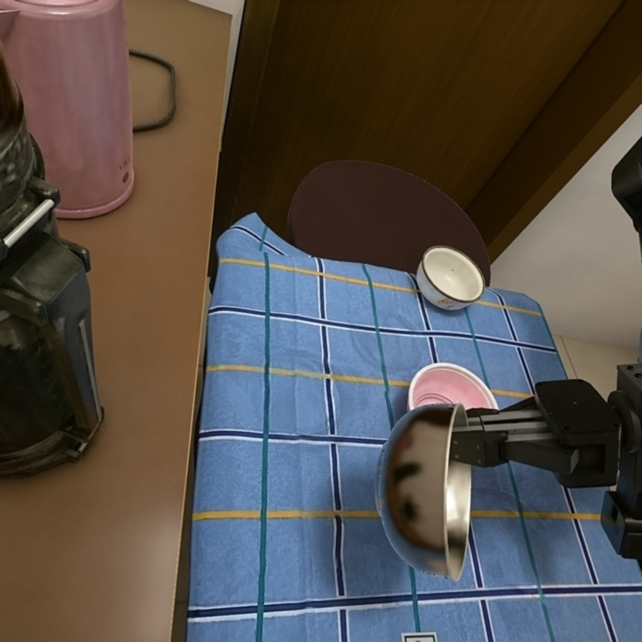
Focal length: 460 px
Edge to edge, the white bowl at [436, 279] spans 10.0 cm.
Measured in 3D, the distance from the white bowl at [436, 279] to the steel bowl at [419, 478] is 47.7 cm.
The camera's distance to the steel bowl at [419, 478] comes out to 30.7 cm.
